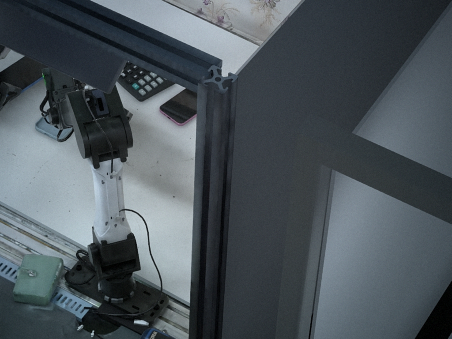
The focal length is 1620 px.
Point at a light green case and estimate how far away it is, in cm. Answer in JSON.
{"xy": [39, 274], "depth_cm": 311.2}
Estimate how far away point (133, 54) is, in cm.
219.5
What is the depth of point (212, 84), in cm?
212.5
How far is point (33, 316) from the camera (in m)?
3.09
